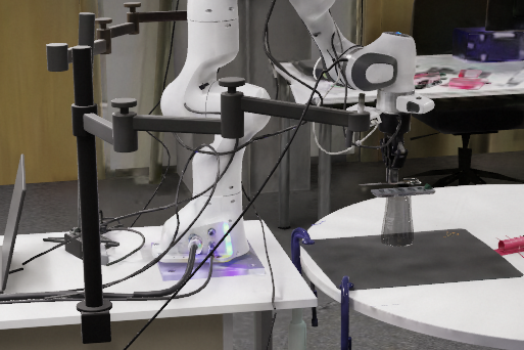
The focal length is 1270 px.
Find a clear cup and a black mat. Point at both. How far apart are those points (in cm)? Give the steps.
Clear cup: at (396, 224), depth ≈ 303.5 cm
Black mat: at (370, 271), depth ≈ 289.1 cm
Offset in the image plane ≈ 13.9 cm
Depth offset = 303.5 - 289.1 = 14.4 cm
Straight-line distance = √(offset in the image plane² + depth offset²) = √(13.9² + 14.4²) = 20.0 cm
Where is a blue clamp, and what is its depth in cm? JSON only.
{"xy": [345, 295], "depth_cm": 271.9}
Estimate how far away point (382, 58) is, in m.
2.870
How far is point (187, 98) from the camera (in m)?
2.775
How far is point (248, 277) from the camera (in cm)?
279.6
